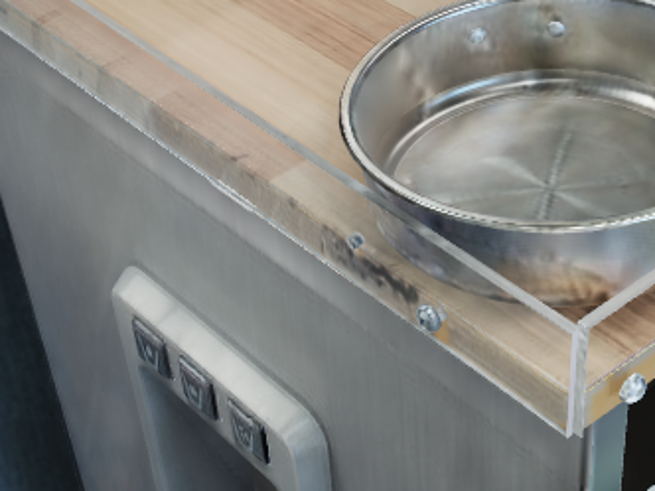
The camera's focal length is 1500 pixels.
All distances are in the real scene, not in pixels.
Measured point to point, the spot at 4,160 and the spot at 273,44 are 208 millimetres apart.
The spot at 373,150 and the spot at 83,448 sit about 379 millimetres from each other.
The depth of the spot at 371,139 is 373 millimetres.
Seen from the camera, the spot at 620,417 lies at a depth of 359 millimetres.
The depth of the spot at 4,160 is 599 millimetres.
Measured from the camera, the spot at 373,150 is 375 millimetres away.
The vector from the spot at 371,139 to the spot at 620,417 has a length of 89 millimetres.
